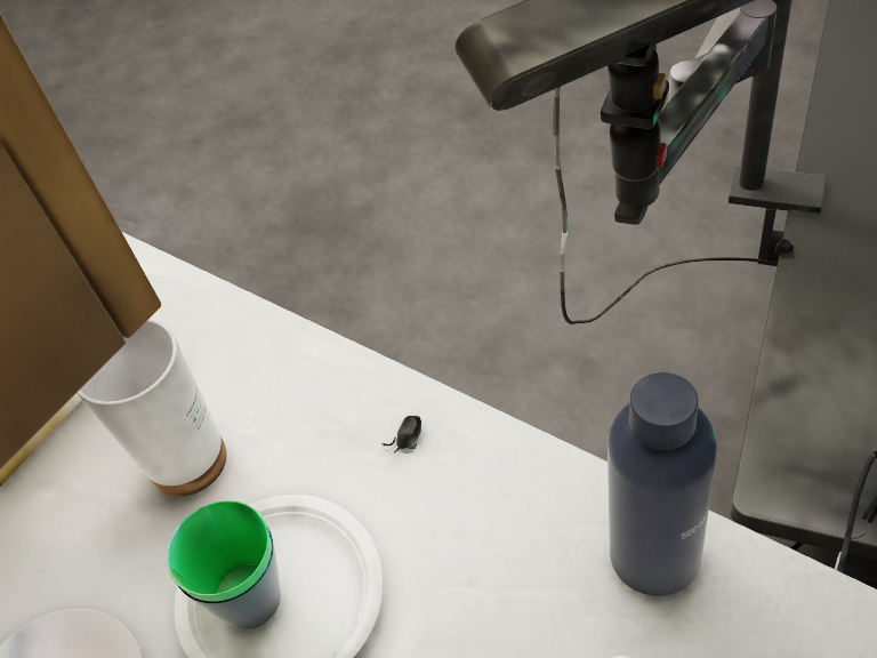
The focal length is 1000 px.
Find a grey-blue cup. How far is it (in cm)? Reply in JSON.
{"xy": [259, 602], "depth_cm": 76.6}
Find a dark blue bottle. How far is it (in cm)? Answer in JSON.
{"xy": [644, 478], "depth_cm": 64.7}
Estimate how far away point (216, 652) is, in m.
0.79
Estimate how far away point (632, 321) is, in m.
2.06
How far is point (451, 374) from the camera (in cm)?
204.3
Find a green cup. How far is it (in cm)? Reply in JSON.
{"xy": [240, 554], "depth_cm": 81.7}
